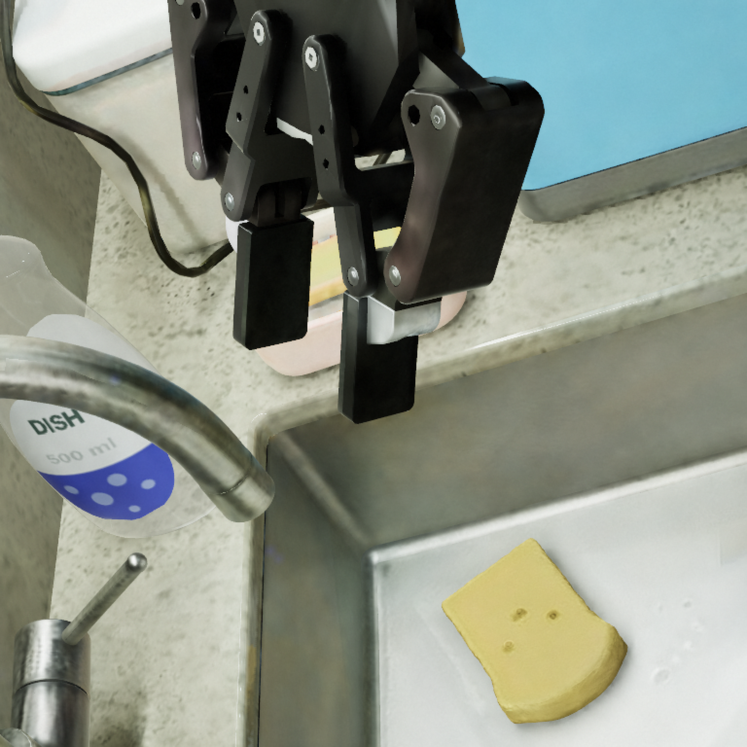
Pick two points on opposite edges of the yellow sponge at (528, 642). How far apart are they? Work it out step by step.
Physical size ≈ 6.8 cm
Opposite edges: (486, 673), (584, 602)
Size in pixels = √((584 − 486)² + (673 − 602)²) = 121 px
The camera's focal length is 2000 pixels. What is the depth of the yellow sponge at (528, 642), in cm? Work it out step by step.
Depth = focal length × physical size ÷ size in pixels = 2000 × 6.8 ÷ 121 = 112.4 cm
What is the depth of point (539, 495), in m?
1.195
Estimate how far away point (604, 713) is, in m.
1.107
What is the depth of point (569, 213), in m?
1.119
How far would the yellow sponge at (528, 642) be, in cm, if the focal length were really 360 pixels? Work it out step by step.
Depth = focal length × physical size ÷ size in pixels = 360 × 6.8 ÷ 121 = 20.2 cm
